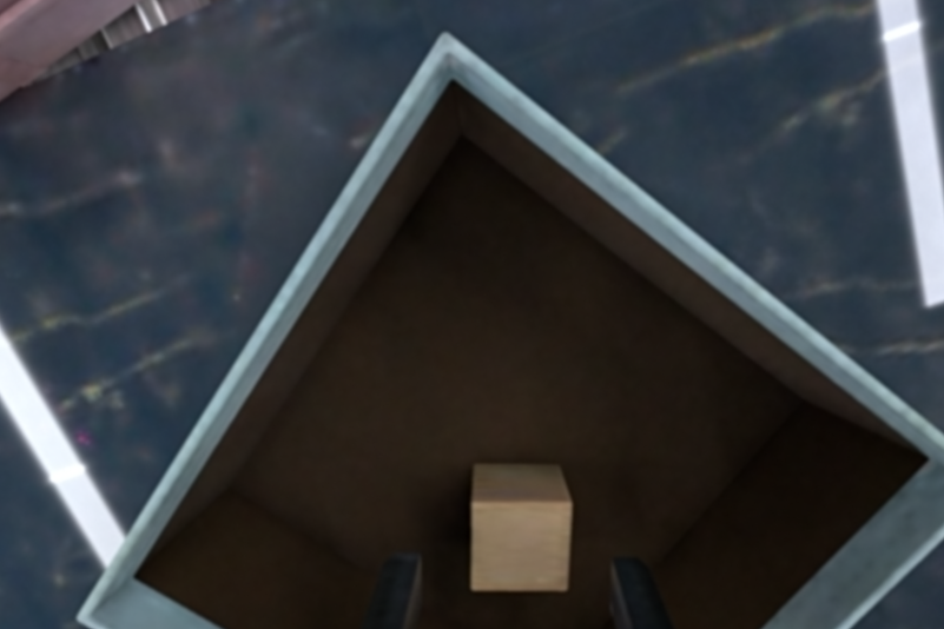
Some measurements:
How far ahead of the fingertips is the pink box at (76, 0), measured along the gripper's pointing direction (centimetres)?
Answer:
Approx. 4 cm.
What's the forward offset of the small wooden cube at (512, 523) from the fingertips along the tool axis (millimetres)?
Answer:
About 17 mm along the axis.
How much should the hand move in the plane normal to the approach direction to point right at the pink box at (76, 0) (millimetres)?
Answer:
You'd move 116 mm to the left and 148 mm up.
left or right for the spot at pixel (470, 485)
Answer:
Easy: left.
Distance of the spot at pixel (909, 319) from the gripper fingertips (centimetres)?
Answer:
Something like 16 cm.
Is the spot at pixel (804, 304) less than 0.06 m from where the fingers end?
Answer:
nope
